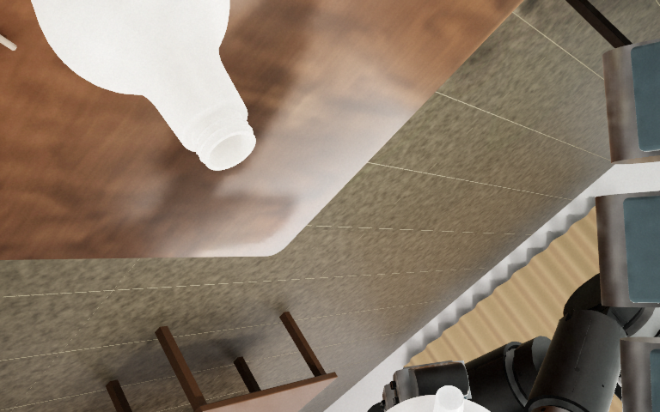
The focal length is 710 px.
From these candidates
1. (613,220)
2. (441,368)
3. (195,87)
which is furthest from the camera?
(441,368)

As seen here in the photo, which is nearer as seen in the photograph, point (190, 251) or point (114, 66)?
point (114, 66)

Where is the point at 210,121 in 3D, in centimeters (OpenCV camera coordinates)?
(-5.0, -3.5, 29.2)

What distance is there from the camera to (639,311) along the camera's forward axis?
20.94 inches

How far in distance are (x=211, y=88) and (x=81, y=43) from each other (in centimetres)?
6.4

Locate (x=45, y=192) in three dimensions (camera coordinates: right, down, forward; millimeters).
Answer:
(-212, -10, 526)

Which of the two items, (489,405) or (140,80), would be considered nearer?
(140,80)

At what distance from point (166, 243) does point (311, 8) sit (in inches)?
11.01

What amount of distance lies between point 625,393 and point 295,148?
53.6cm

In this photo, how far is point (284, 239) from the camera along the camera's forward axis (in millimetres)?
816

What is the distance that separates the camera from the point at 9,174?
49.1 cm

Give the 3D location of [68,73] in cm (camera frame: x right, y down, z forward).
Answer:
(-16.5, -8.4, 44.7)

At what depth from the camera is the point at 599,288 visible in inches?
21.69

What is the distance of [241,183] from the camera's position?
666 millimetres

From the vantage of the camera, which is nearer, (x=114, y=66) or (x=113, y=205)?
(x=114, y=66)

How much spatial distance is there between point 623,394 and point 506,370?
47.1cm

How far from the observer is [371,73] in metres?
0.637

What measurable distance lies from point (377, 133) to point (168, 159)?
0.243 m

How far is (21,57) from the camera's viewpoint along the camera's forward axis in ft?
1.374

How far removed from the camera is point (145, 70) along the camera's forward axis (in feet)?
0.999

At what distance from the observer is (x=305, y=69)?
1.901 feet

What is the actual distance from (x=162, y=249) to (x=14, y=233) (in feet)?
0.538

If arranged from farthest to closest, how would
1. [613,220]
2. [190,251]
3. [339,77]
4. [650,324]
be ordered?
[190,251] > [339,77] > [650,324] > [613,220]
